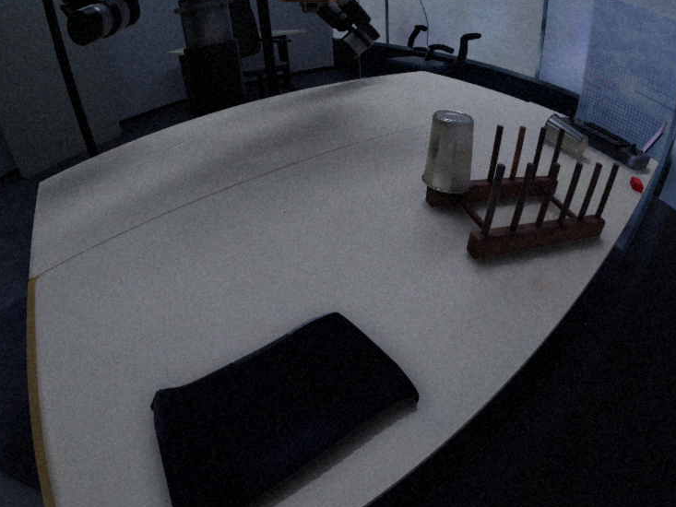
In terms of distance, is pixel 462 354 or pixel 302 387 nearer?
pixel 302 387

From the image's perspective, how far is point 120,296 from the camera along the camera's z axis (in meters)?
0.312

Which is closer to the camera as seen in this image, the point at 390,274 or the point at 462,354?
the point at 462,354

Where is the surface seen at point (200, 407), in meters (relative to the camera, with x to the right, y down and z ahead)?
(-0.085, 0.097, 0.201)

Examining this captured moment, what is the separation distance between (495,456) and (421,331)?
34.88 inches

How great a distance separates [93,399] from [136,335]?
71 millimetres

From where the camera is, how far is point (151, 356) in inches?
10.16

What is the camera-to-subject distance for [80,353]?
0.836 ft

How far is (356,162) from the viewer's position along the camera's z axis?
1.719 feet

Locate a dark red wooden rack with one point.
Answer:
(560,232)

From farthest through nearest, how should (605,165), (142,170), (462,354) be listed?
(605,165) > (142,170) > (462,354)

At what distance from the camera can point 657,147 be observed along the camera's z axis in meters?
1.283

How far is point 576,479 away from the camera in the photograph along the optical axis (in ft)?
2.569

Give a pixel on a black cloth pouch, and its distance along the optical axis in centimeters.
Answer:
(314, 401), 20.7 centimeters

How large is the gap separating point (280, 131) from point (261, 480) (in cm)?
59.4

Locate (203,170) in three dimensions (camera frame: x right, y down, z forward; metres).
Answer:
(-0.205, -0.134, 0.526)

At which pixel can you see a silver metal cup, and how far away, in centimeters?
(449, 173), 39.1 centimeters

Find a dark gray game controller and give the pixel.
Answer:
[612, 147]

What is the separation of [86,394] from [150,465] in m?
0.092

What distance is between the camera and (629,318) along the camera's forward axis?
4.168 feet

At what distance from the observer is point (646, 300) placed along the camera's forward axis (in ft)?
4.447
